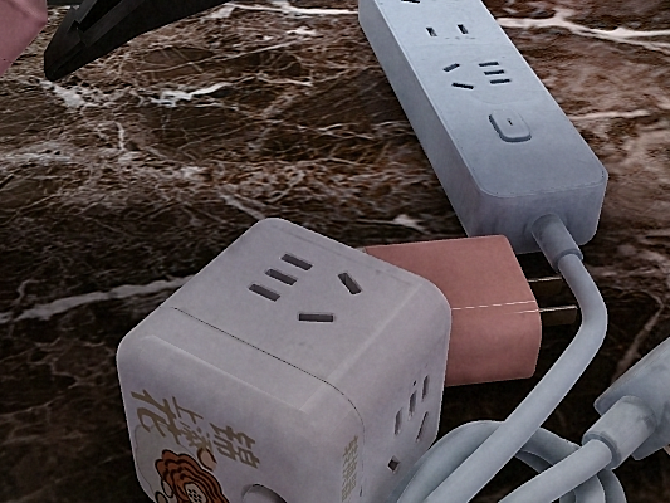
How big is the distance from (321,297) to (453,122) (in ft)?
0.435

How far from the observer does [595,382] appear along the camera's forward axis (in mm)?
282

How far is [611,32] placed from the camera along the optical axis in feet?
1.471

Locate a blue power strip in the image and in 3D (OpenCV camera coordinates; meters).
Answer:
(446, 45), at (0.043, -0.078, 0.376)

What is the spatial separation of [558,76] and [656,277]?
0.423ft

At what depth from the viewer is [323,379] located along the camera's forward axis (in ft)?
0.664

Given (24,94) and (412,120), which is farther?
(24,94)

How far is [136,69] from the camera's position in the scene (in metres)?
0.416

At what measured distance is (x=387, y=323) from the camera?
215mm

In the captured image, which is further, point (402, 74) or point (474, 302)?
point (402, 74)

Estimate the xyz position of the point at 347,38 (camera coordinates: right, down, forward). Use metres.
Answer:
(0.006, -0.095, 0.440)

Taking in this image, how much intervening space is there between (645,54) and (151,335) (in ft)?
0.986

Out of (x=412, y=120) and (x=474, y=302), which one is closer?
(x=474, y=302)

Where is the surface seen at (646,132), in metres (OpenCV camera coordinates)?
(0.121, -0.046, 0.384)

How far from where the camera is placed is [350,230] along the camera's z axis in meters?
0.334

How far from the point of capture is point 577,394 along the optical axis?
27.8cm

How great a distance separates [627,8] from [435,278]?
255 millimetres

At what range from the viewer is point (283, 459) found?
19.7 centimetres
